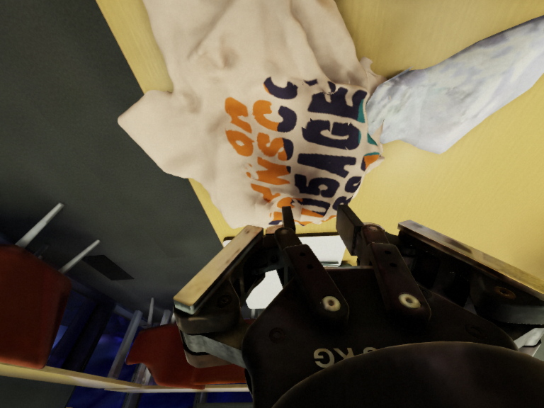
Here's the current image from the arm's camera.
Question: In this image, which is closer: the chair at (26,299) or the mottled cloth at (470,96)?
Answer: the mottled cloth

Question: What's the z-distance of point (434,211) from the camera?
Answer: around 30.1 cm

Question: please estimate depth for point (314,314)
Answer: around 7.0 cm

